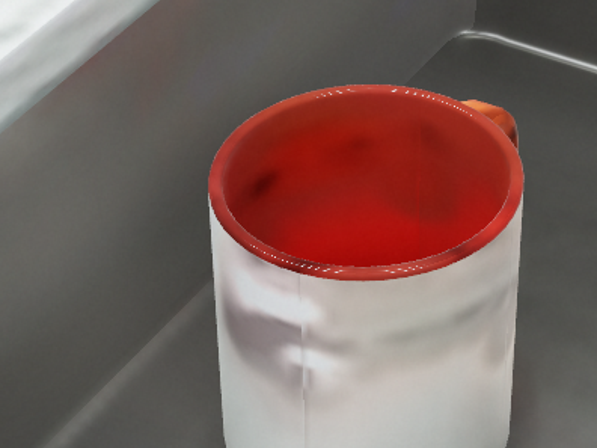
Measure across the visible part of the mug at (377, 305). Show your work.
Physical size ≈ 8.2 cm
Edges: (215, 305), (517, 305)
Apparent size = 517 − 215 = 302 px
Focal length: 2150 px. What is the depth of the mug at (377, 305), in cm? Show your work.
Distance from the camera = focal length × physical size ÷ apparent size = 2150 × 8.2 ÷ 302 = 58.4 cm
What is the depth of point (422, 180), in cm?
62.3
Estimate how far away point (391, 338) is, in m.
0.562
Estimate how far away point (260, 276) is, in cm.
56.0
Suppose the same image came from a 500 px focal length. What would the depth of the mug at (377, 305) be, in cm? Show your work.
Distance from the camera = focal length × physical size ÷ apparent size = 500 × 8.2 ÷ 302 = 13.6 cm
